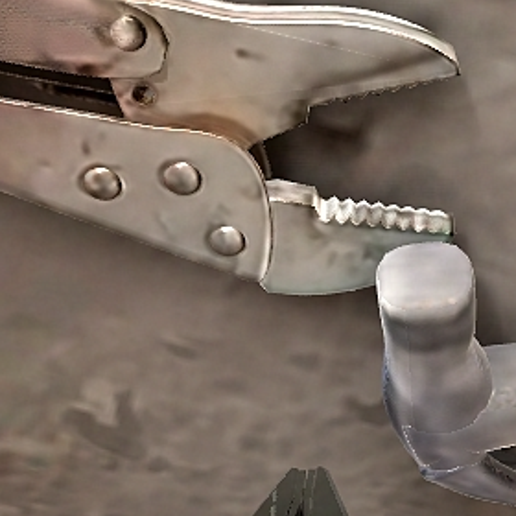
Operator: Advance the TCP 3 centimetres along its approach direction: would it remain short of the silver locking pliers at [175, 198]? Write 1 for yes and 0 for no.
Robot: 1
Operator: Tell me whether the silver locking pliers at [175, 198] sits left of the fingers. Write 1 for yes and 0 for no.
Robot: 1
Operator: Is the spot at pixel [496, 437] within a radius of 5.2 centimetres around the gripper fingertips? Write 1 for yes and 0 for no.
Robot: 0
